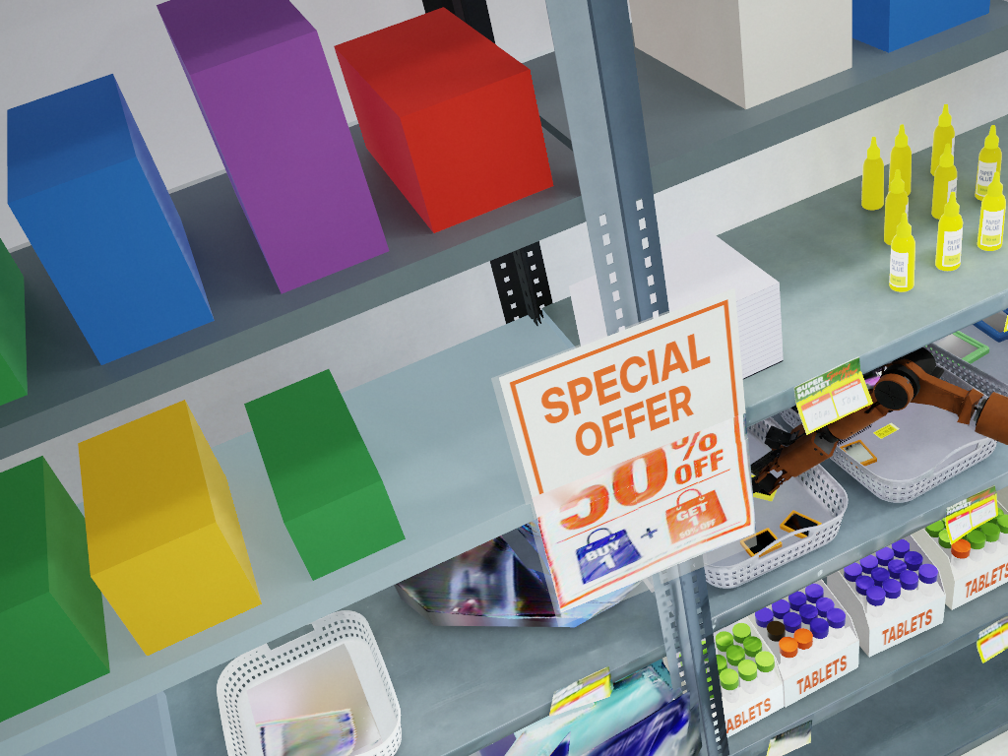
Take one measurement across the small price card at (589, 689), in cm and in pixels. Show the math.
True span ≈ 10.0 cm
Endpoints: (551, 706), (612, 680)
Apparent span = √((612 − 551)² + (706 − 680)²) = 66 px
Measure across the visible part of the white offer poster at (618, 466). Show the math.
True span ≈ 30.5 cm
Endpoints: (525, 502), (746, 418)
Apparent span = √((746 − 525)² + (502 − 418)²) = 236 px
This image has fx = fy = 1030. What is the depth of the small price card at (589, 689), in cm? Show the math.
Depth = focal length × true span / apparent span = 1030 × 10.0 / 66 = 156.1 cm
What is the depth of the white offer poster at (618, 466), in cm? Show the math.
Depth = focal length × true span / apparent span = 1030 × 30.5 / 236 = 133.1 cm
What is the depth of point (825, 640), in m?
1.80
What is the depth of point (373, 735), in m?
1.49
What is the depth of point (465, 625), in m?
1.65
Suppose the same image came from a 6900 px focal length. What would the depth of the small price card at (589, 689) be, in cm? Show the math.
Depth = focal length × true span / apparent span = 6900 × 10.0 / 66 = 1045.5 cm
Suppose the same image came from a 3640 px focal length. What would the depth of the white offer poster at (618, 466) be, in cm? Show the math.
Depth = focal length × true span / apparent span = 3640 × 30.5 / 236 = 470.4 cm
